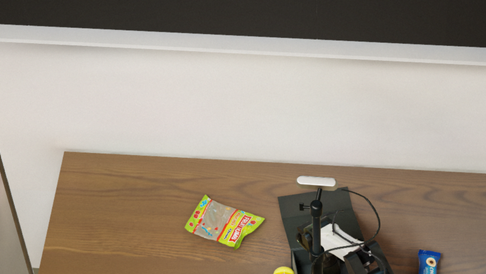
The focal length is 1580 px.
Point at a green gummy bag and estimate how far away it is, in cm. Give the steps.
Position in the image: (223, 224)
Opposite edges: (194, 211), (248, 233)
Apparent size = sqrt((248 - 194)**2 + (233 - 211)**2) = 58 px
Real size ~ 16.9 cm
Distance = focal length * real size / apparent size = 1580 * 16.9 / 58 = 460.4 cm
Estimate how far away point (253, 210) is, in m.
4.435
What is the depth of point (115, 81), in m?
4.428
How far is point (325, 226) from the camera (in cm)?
401.4
